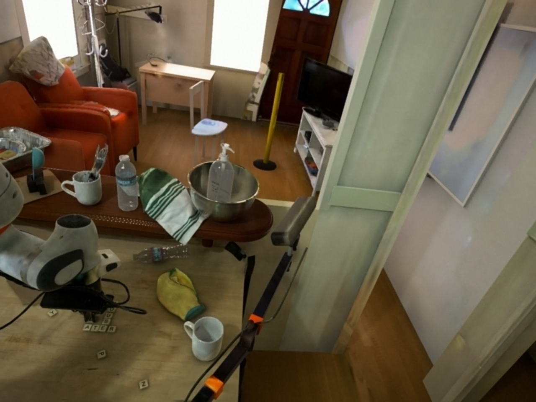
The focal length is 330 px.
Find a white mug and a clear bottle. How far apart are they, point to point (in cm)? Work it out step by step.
White mug: at (208, 332), depth ≈ 95.4 cm
Clear bottle: at (143, 257), depth ≈ 116.2 cm
Offset across the image ≈ 32.0 cm
Depth offset = 116.2 - 95.4 = 20.8 cm
Straight-line distance = sqrt(offset across the image^2 + depth offset^2) = sqrt(32.0^2 + 20.8^2) = 38.2 cm
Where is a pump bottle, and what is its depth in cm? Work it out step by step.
Position in the image: (218, 176)
Edge pixels: (208, 179), (233, 182)
Span in the image = sqrt((233 - 208)^2 + (182 - 179)^2) = 25 px
True span ≈ 8.5 cm
Depth = focal length * true span / span in the image = 330 * 8.5 / 25 = 112.2 cm
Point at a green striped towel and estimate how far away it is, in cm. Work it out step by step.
Position in the image: (182, 215)
Edge pixels: (153, 219), (183, 185)
Span in the image = sqrt((183 - 153)^2 + (219 - 185)^2) = 45 px
True span ≈ 16.8 cm
Depth = focal length * true span / span in the image = 330 * 16.8 / 45 = 123.2 cm
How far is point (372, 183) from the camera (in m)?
1.425
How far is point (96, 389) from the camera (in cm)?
81.4
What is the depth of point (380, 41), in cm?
111.9
